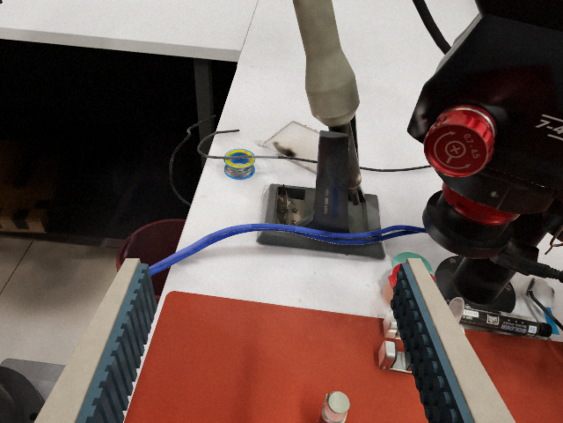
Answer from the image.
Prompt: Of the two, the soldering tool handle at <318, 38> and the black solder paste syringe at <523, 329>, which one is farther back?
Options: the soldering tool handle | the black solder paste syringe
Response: the black solder paste syringe

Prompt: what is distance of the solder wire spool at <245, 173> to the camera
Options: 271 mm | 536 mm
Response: 536 mm

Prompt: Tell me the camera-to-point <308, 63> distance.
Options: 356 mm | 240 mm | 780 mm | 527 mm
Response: 356 mm

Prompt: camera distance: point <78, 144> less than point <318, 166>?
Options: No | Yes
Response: No

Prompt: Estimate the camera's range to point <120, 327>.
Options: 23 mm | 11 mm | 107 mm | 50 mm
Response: 107 mm

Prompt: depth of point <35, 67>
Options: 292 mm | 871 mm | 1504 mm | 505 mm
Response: 1504 mm

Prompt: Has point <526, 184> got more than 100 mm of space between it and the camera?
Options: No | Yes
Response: Yes

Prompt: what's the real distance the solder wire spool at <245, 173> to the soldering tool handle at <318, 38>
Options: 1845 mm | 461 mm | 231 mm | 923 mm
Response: 231 mm

